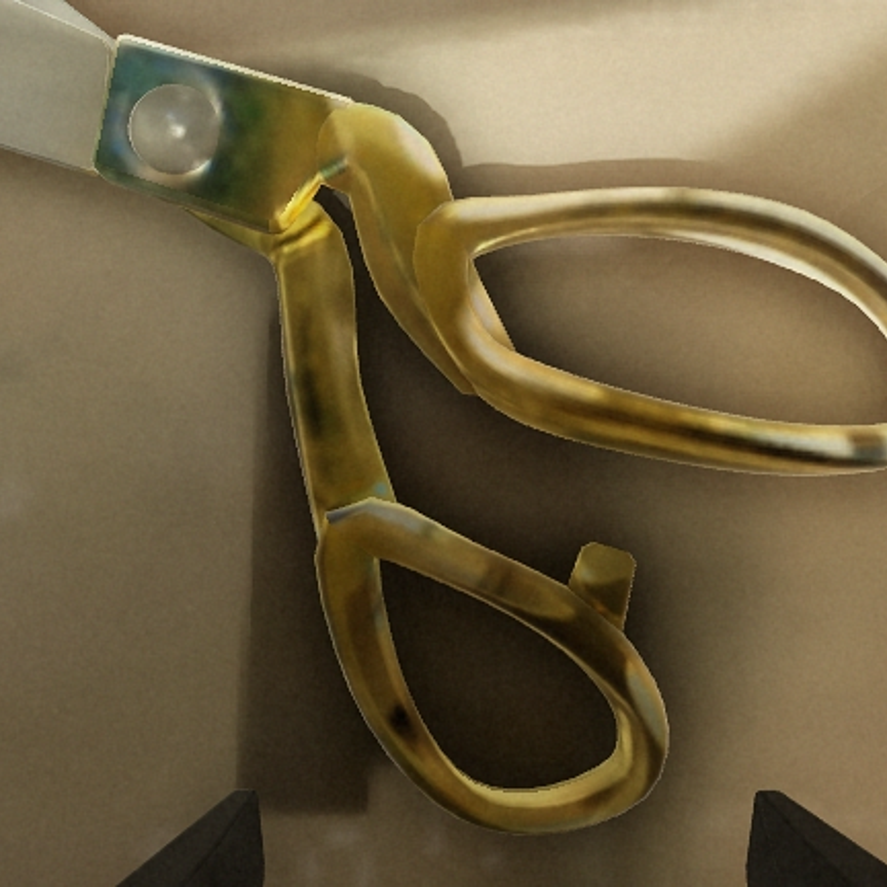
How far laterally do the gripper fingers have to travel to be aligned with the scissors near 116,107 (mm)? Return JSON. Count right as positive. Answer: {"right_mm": -58}
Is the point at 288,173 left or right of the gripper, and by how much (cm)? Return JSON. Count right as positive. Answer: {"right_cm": -3.2}
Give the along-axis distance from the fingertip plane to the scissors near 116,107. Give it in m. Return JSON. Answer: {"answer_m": 0.051}
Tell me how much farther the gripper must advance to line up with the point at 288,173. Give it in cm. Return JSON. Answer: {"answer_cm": 4.7}
